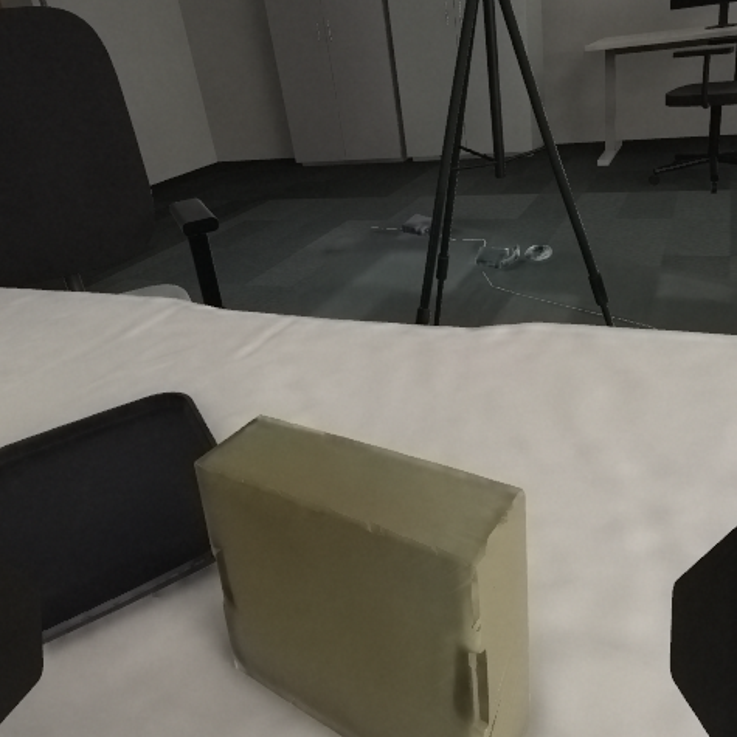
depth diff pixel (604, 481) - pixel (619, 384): -8.6 centimeters
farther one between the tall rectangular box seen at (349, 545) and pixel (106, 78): pixel (106, 78)
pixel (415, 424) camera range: 44.8 centimeters
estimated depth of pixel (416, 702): 22.3 centimeters
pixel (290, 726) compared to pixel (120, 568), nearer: pixel (290, 726)
